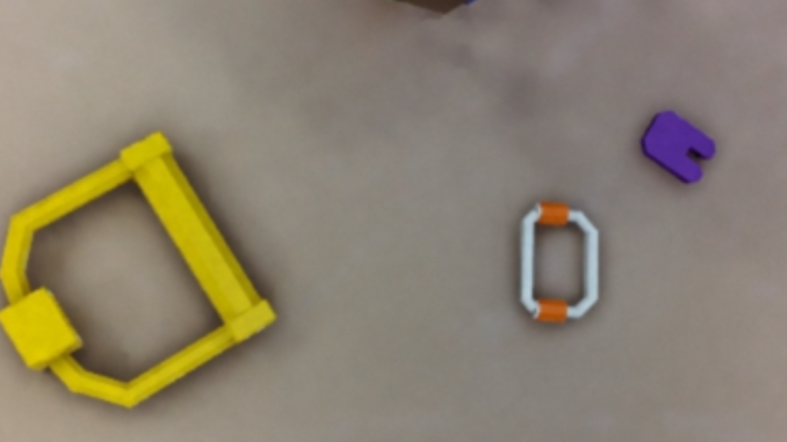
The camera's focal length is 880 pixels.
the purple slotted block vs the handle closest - the handle
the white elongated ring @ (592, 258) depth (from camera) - 0.41 metres
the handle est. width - 0.09 metres
